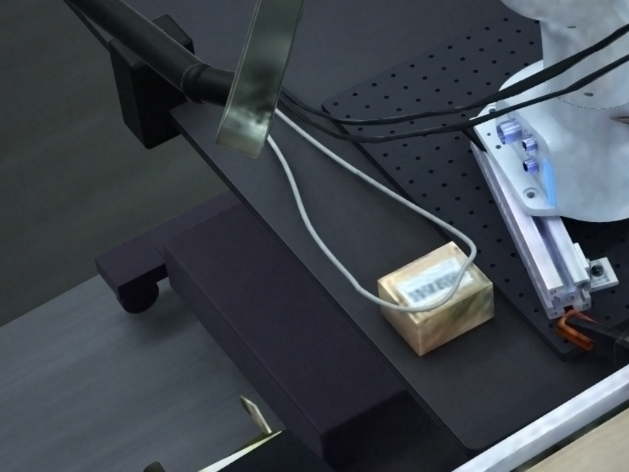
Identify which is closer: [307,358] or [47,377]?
[307,358]

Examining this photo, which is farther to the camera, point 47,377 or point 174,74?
point 47,377

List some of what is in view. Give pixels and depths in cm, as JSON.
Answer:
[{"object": "white cable", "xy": [321, 245], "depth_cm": 237.0}, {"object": "small carton", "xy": [431, 334], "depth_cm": 231.0}]

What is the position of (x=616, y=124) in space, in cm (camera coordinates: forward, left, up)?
(227.1, -29.5, 10.9)

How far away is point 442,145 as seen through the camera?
2.511 metres

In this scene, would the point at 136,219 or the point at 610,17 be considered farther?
the point at 136,219

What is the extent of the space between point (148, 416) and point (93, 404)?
84 mm

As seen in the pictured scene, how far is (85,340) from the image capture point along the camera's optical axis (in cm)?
334.5

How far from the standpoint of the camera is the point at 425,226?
8.031 ft

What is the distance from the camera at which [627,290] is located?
2.341 meters

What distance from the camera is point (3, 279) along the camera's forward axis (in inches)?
135.50

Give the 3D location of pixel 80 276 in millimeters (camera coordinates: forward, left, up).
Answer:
(3432, 346, -59)

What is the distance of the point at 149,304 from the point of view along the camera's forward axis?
3.354 metres

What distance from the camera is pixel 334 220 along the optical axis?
2.468m

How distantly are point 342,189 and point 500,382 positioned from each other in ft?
1.056

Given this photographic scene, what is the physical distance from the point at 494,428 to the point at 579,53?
41.3 centimetres

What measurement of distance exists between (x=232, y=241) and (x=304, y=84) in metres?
0.589

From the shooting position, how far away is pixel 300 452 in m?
1.662
